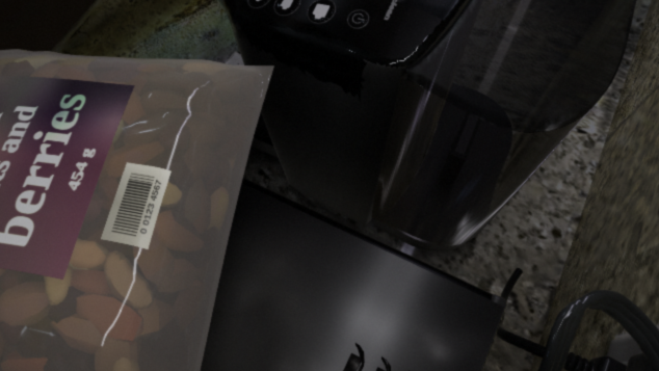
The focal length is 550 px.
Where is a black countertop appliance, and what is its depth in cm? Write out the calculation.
Pixel: (578, 25)
Edge pixels: (453, 21), (603, 93)
Span in pixels = √((603 - 453)² + (93 - 21)²) = 166 px
Actual span ≈ 7.8 cm
Depth = focal length × actual span / span in pixels = 550 × 7.8 / 166 = 25.8 cm
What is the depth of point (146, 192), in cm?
18.1
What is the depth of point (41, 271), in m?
0.171
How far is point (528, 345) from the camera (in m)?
0.314
